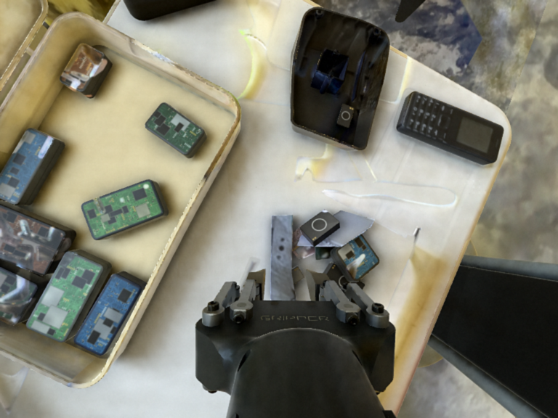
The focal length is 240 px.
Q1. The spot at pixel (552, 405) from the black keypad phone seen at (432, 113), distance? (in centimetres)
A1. Roughly 34.3 cm in a straight line.

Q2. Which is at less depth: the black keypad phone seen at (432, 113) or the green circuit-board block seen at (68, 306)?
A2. The green circuit-board block is in front.

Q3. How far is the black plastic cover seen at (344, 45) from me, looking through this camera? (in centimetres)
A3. That's 26.8 cm.

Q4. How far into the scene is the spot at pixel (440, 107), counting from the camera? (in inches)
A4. Approximately 10.7 in.

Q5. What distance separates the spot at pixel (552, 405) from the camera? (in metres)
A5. 0.258 m from the camera.

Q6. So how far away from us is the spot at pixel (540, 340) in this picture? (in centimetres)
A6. Roughly 29.3 cm.

